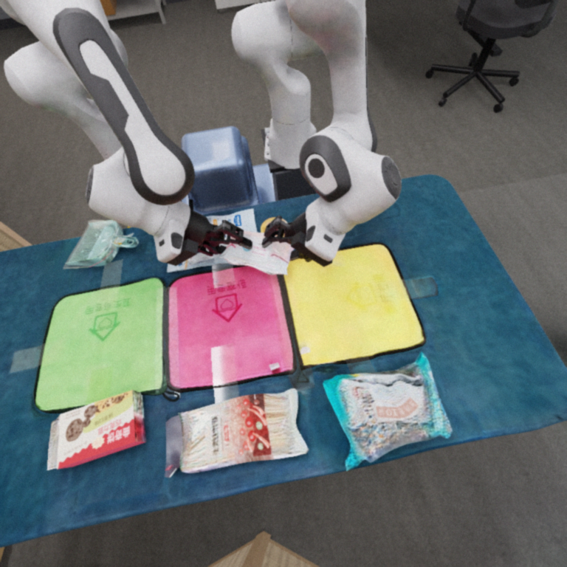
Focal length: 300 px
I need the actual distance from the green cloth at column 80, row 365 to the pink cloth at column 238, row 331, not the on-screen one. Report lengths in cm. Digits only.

37.3

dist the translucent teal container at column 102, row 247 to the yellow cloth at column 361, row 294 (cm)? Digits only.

68.1

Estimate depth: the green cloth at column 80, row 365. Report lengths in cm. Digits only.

70.2

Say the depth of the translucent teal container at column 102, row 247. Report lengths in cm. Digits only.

80.2

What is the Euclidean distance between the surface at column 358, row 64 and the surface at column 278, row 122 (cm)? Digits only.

39.6

